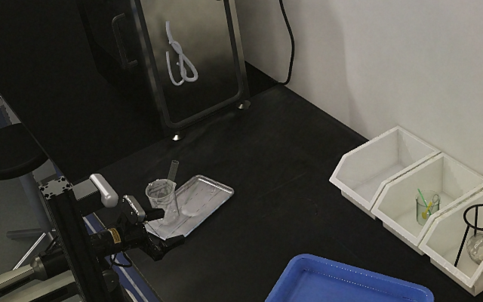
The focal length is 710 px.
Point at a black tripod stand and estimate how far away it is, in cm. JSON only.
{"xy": [476, 214], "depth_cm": 159.9}
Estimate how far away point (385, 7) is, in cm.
171.8
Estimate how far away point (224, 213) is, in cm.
188.4
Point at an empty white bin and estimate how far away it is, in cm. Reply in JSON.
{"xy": [393, 153], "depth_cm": 191.1}
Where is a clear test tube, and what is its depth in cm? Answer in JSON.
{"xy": [171, 178], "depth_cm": 182.8}
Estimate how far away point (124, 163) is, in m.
2.129
